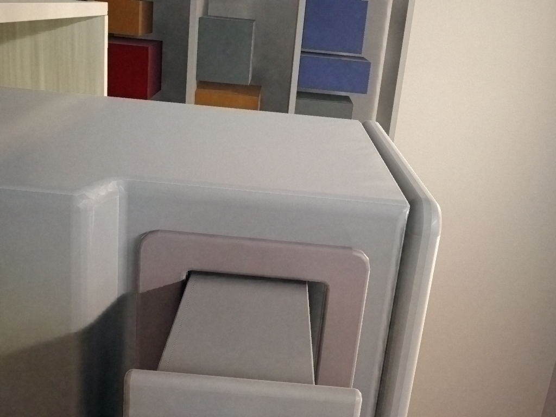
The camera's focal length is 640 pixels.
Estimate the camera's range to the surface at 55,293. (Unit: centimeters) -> 18 centimeters
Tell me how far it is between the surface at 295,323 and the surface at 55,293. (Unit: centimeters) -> 7 centimeters
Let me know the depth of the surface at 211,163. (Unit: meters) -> 0.21 meters
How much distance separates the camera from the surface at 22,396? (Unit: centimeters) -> 19 centimeters
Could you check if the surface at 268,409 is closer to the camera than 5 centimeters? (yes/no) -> No
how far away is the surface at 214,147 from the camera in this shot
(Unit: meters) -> 0.23 meters
